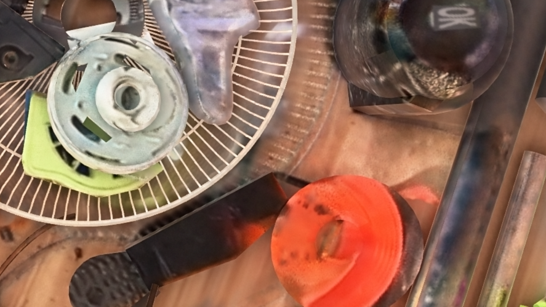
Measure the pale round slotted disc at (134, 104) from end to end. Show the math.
Real size ≈ 11.5 cm
Edges: (51, 78), (187, 121)
Size in pixels = √((187 - 51)² + (121 - 78)²) = 143 px
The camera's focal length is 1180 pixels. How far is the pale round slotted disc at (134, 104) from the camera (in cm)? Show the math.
Distance from the camera = focal length · real size / size in pixels = 1180 · 11.5 / 143 = 94.9 cm
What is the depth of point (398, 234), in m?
0.96
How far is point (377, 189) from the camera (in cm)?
95.4
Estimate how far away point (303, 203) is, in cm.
95.1
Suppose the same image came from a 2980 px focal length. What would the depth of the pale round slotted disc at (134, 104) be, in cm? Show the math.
Distance from the camera = focal length · real size / size in pixels = 2980 · 11.5 / 143 = 239.7 cm
